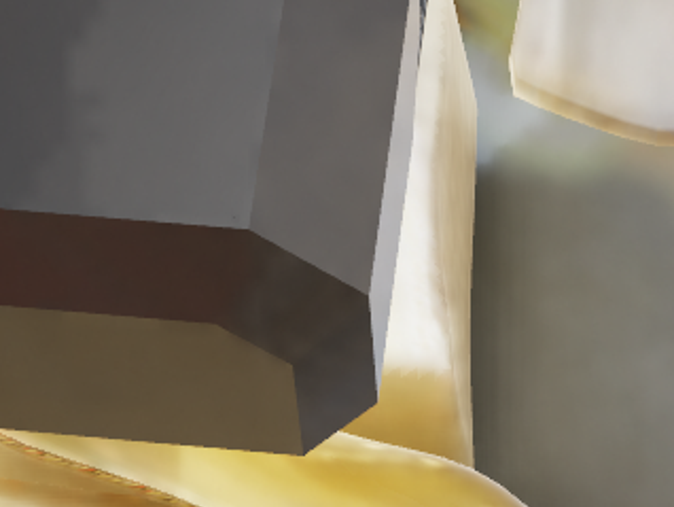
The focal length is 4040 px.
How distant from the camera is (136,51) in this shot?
321 mm

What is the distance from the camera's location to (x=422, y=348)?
458 mm

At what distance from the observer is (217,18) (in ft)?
1.06

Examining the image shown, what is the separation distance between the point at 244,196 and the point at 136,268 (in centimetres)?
1.0

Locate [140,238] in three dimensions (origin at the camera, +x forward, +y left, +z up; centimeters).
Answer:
(31.4, 1.5, 0.1)

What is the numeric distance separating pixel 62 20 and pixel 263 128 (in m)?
0.02

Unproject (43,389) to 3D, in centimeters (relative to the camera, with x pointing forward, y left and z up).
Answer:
(32.9, 2.4, -1.1)

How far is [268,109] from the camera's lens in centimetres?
31.8

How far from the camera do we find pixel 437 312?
46.0 centimetres

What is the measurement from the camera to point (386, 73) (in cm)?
32.9

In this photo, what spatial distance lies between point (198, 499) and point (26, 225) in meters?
0.11

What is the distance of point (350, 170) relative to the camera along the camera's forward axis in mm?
323

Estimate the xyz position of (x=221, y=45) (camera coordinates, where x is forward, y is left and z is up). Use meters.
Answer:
(0.321, 0.009, 0.017)

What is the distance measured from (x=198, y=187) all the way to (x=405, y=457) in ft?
0.42

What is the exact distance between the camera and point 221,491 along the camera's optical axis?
421 millimetres

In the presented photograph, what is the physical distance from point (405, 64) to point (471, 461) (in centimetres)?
14.9

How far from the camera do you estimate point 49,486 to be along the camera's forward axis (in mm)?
427
